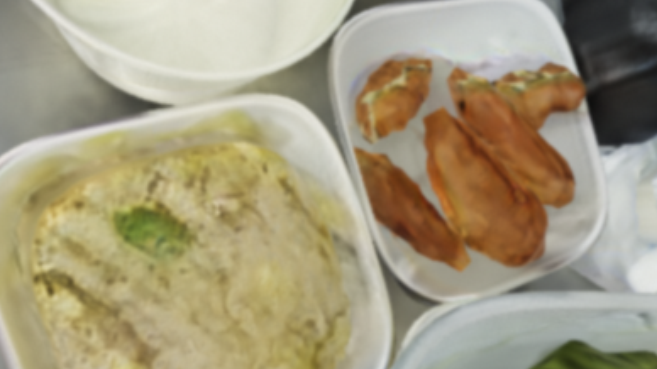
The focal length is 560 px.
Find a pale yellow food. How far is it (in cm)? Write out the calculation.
Pixel: (200, 307)
Endpoints: (50, 342), (333, 248)
Size in the image = √((333 − 50)² + (342 − 248)²) = 298 px
Actual size ≈ 11.8 cm
Distance = focal length × actual size / size in the image = 560 × 11.8 / 298 = 22.2 cm
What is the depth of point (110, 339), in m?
0.207
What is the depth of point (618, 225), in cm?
34.7
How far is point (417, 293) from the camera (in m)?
0.259
